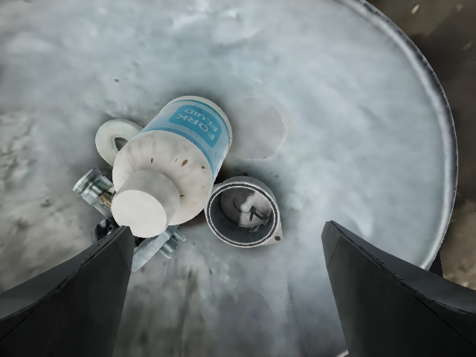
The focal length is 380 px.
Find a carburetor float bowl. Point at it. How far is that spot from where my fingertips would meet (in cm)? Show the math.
Where the fingertips would meet: at (226, 219), depth ≈ 14.5 cm
Carburetor float bowl: at (242, 215), depth ≈ 30.2 cm
Forward = object depth - fingertip depth = 30.2 - 14.5 = 15.7 cm
Right of the fingertips ≈ 0.7 cm
Down from the fingertips ≈ 1.4 cm
Distance = √(forward² + right² + down²) = √(15.7² + 0.7² + 1.4²) = 15.8 cm
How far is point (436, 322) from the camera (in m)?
0.07
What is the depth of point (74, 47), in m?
0.23
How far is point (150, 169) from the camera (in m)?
0.19
